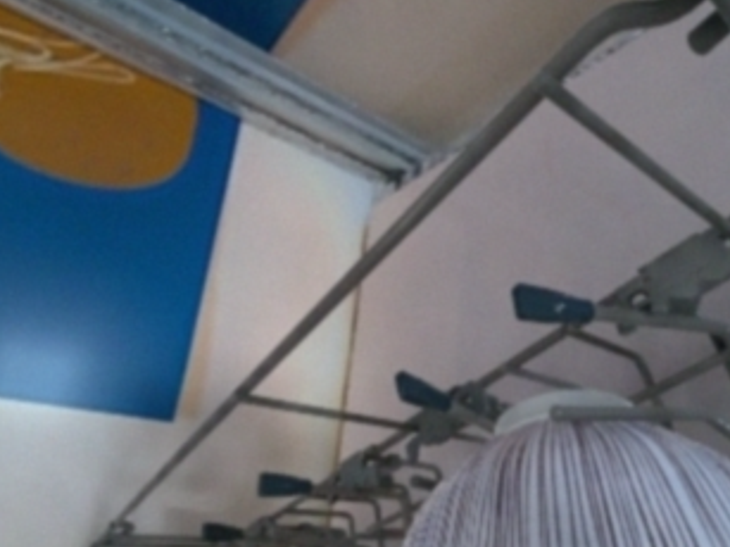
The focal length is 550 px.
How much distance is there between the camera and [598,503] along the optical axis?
10.2 centimetres

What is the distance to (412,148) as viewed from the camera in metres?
0.54

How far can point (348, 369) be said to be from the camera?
48.2 cm

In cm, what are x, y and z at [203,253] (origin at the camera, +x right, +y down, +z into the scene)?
(-11.5, -1.0, 44.6)

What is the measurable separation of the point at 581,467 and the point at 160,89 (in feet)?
1.46

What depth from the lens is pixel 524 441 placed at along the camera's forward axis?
13.0cm

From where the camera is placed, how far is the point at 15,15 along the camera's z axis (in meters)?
0.43

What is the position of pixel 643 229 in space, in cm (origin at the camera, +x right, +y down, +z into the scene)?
(14.2, -2.0, 25.8)

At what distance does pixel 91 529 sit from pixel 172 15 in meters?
0.37

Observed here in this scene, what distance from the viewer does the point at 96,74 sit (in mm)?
444

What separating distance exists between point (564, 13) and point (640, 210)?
0.19 meters

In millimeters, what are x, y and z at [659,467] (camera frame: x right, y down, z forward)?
(66, 43, 107)

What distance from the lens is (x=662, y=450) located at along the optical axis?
0.11m

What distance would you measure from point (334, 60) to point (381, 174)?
0.11 meters

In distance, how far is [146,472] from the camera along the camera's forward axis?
0.38 metres

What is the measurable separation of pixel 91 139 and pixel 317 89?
18.0 centimetres

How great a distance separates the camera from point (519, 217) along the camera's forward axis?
1.120 feet
